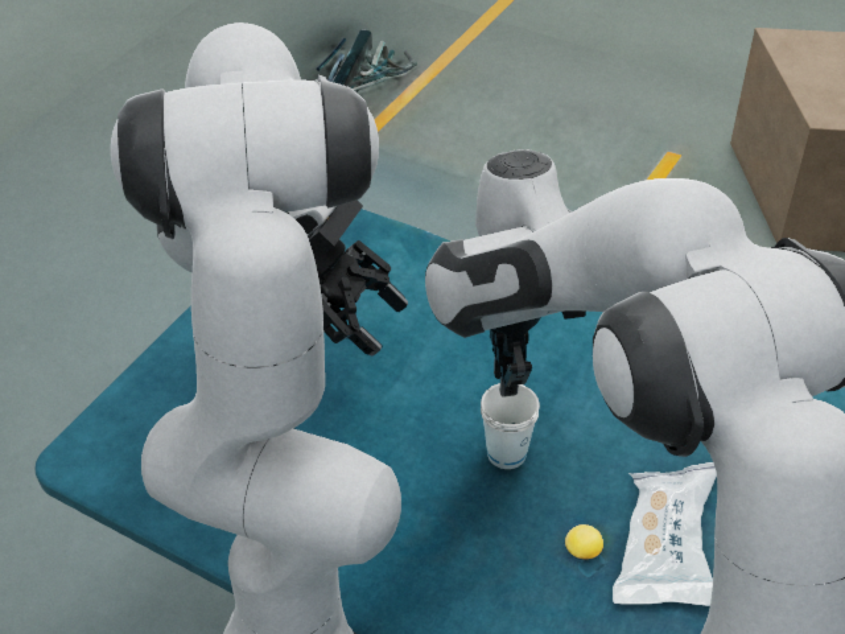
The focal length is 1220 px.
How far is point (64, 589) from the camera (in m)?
2.311
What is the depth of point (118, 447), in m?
1.633
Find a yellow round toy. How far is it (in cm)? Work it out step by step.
Pixel: (581, 546)
Opposite edges: (565, 541), (603, 541)
Size in pixels = 603 − 565 = 38 px
Physical size ≈ 4.7 cm
Distance from the camera = focal length × physical size ÷ size in pixels = 1220 × 4.7 ÷ 38 = 150.9 cm
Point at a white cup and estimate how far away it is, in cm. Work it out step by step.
Pixel: (511, 448)
Opposite edges: (484, 425), (533, 427)
Size in pixels = √((533 − 484)² + (427 − 425)²) = 49 px
Physical size ≈ 6.1 cm
Distance from the camera = focal length × physical size ÷ size in pixels = 1220 × 6.1 ÷ 49 = 151.9 cm
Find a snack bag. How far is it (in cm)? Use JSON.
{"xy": [662, 530], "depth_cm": 149.4}
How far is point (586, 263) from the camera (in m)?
1.014
